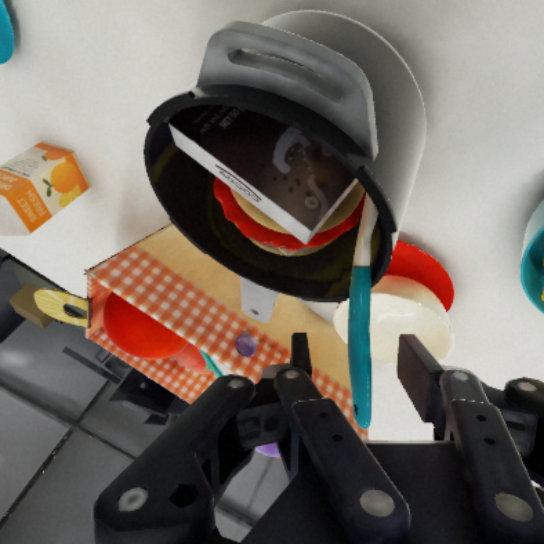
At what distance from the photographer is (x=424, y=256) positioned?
23.1cm

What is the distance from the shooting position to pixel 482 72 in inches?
6.14

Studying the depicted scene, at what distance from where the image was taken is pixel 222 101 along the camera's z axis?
0.11 metres

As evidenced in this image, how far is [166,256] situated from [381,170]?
0.21m

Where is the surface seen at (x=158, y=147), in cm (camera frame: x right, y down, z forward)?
(-4.9, -5.3, 15.8)

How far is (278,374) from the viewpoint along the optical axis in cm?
12.2

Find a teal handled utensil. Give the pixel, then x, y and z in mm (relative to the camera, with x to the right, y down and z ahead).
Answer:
(361,398), at (39, 55, 156)

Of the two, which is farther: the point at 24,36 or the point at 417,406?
the point at 24,36

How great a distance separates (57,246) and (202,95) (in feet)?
1.58

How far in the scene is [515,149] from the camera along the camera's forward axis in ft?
0.56

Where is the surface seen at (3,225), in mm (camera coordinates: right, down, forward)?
(-211, -36, 293)

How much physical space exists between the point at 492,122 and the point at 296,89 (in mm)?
114

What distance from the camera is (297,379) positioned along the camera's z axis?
119 mm

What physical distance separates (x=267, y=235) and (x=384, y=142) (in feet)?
0.22

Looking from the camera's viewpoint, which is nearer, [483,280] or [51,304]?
[483,280]

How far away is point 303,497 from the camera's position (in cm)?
7.7

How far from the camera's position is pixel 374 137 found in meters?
0.12

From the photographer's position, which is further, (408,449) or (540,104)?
(540,104)
